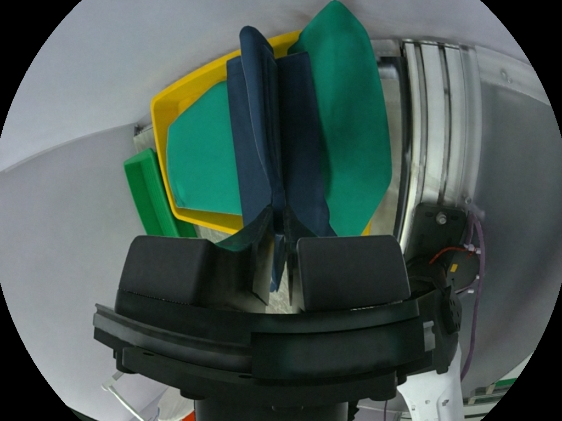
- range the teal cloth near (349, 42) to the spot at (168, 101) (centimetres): 34.1
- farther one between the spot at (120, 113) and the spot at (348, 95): spot at (120, 113)
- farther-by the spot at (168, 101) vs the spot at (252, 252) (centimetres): 22.4
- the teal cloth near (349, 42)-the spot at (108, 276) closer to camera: teal cloth near (349, 42)
